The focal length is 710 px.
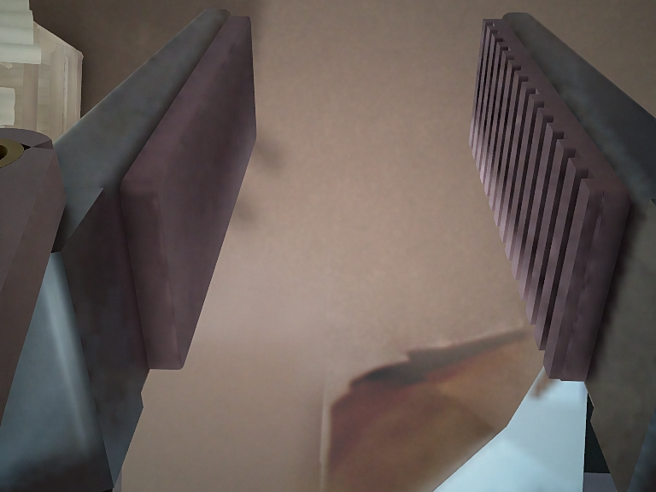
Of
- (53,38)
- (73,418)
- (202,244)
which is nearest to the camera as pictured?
(73,418)

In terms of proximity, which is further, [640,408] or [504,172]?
[504,172]

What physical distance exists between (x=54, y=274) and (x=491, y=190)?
2.45 inches

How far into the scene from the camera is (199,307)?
0.237 feet

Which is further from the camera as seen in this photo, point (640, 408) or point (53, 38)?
point (53, 38)

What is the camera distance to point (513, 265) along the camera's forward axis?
0.260 feet

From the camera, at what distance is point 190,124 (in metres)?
0.067

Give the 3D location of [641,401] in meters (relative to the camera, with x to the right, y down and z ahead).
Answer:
(0.023, 0.011, 0.051)

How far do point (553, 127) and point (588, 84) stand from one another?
12 millimetres

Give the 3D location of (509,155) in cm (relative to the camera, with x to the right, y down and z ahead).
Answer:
(2.2, -1.1, 8.4)

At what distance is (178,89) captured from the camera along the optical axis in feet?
0.244

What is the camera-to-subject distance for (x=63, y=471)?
0.176 feet

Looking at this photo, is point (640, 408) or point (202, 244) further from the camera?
point (202, 244)

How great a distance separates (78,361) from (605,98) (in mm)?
55

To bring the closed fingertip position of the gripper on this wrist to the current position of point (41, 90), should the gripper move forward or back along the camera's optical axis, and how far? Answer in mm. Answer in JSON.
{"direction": "forward", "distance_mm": 150}

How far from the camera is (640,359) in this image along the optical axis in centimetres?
5.2

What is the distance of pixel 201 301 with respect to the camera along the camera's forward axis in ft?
0.239

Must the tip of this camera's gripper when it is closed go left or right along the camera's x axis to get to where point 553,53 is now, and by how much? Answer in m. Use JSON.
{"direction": "right", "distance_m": 0.021}

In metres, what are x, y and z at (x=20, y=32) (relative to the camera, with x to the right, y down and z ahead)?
(-0.071, -0.049, 0.162)

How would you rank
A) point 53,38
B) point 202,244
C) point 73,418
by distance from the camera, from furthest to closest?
point 53,38
point 202,244
point 73,418

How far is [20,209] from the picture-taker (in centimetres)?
3.9

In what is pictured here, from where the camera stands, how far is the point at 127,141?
61 millimetres

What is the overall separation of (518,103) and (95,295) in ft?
0.167

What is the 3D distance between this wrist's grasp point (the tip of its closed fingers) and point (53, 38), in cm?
18.0

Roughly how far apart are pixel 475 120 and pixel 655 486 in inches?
2.61

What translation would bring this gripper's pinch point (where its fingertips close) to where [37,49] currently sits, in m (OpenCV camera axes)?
(-0.073, -0.021, 0.057)
